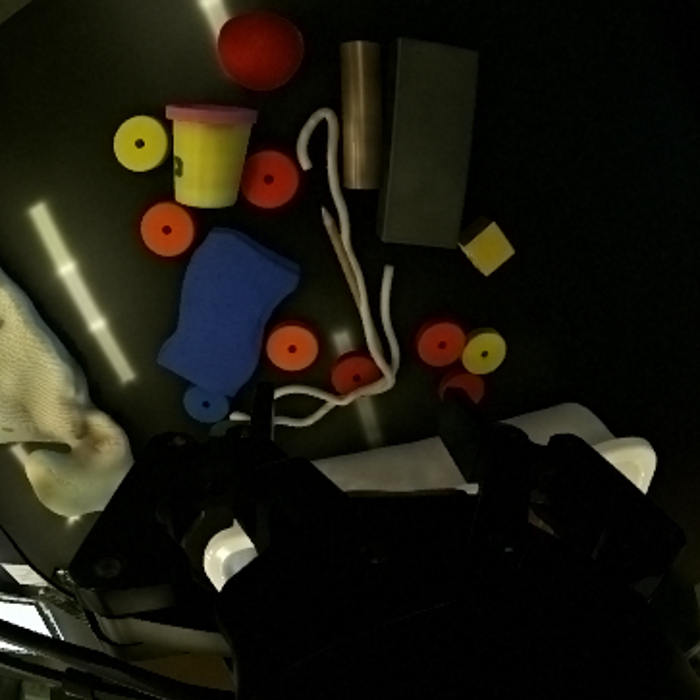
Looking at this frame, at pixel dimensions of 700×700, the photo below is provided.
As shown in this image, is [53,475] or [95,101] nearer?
[95,101]

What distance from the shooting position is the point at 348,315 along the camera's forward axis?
1.012 ft

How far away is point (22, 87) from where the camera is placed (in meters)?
0.20

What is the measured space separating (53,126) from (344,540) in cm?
30.5

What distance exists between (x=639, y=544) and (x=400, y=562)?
2.39 inches

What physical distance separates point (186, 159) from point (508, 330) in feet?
0.85

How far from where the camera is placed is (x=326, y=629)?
6.2 centimetres

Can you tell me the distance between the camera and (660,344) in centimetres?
35.1

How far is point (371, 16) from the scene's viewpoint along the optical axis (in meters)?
0.21

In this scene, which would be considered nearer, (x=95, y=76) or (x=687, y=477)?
(x=95, y=76)

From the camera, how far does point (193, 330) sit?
279 mm

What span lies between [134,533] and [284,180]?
22.5 cm

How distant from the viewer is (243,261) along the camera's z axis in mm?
261

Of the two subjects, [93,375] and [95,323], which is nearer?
[95,323]

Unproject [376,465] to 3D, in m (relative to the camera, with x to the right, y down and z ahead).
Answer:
(0.022, 0.090, 0.330)

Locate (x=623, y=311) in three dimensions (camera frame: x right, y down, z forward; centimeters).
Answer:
(24.2, -3.5, 33.0)

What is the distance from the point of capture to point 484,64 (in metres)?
0.23
